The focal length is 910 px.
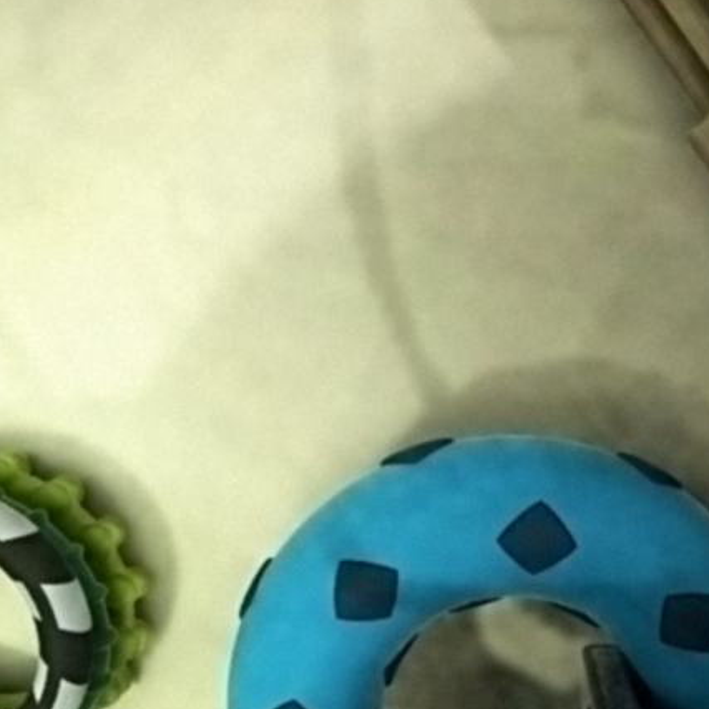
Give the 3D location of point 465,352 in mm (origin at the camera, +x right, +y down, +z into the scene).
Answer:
(24, 0, 191)

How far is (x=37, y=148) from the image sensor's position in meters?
0.204

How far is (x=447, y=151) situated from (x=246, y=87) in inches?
1.61

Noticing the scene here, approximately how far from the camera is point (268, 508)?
0.659ft

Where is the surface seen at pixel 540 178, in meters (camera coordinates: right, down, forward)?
(0.038, -0.034, 0.186)

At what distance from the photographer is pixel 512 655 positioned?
193mm

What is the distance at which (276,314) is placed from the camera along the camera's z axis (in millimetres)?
197

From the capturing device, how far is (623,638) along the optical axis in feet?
0.447

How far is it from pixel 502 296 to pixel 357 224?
32 mm

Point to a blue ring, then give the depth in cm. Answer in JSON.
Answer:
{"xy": [387, 568], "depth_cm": 13.4}

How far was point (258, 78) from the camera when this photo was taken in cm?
19.5

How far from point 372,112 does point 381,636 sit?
10.5 centimetres

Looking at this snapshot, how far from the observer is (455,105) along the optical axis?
18.8 centimetres

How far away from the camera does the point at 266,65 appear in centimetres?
19.4

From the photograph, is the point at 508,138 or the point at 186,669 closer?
the point at 508,138

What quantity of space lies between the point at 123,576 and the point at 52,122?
0.301 ft
